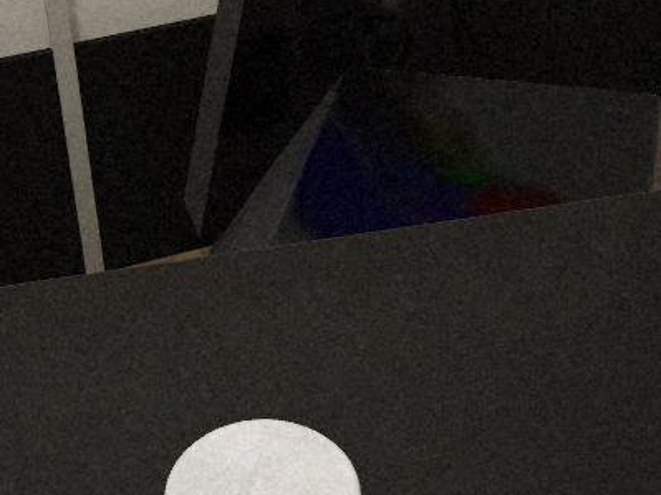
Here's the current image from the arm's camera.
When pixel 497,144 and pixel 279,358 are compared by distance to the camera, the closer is pixel 279,358.
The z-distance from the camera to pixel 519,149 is 119 cm.
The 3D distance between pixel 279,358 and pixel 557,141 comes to 79 cm.
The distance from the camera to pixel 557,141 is 120 cm.
